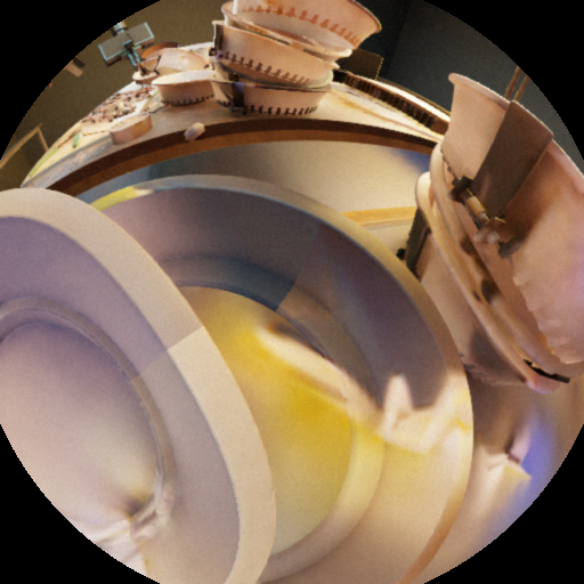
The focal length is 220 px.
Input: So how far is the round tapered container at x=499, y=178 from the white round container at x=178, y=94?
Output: 38.2 cm
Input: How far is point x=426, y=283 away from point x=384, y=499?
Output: 10.5 cm
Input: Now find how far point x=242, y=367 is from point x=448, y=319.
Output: 9.8 cm
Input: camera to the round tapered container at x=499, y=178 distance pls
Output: 3.7 cm
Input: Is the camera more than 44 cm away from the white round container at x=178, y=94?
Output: no
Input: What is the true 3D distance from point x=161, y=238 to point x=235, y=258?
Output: 3.5 cm
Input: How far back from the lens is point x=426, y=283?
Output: 10.4 cm
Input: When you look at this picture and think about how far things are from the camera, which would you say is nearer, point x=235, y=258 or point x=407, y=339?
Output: point x=407, y=339
